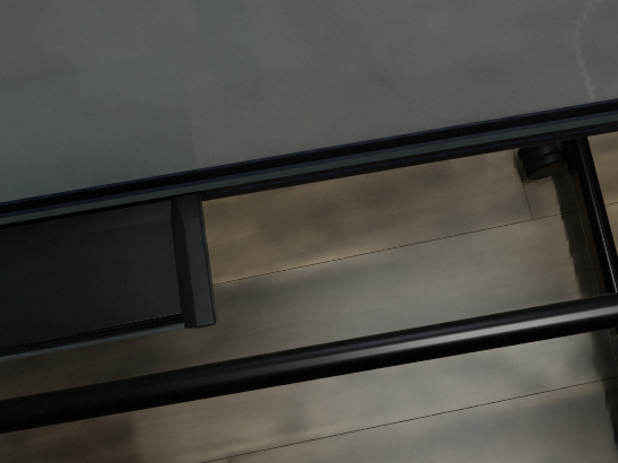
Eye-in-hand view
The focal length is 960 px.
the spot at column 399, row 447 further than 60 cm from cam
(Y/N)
Y
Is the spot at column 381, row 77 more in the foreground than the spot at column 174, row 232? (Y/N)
Y
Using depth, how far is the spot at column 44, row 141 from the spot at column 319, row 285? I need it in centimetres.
88.9
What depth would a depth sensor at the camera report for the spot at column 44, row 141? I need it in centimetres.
25.1
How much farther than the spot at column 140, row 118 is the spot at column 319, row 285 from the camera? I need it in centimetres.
88.5
